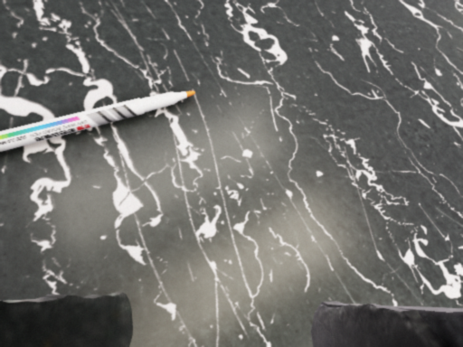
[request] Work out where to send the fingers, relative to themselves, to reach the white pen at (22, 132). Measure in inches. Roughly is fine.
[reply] 4 inches left, 0 inches up, 5 inches forward
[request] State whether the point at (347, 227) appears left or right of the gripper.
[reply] right
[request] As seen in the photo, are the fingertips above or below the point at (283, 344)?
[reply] above
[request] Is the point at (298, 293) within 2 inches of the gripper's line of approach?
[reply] no
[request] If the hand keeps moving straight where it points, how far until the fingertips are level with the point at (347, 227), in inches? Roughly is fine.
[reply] 5 inches
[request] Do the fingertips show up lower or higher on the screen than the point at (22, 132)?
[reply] lower
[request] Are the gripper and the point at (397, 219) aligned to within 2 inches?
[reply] no
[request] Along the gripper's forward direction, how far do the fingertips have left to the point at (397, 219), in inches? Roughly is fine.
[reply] 5 inches
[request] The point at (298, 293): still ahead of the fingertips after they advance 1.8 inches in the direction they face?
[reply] yes
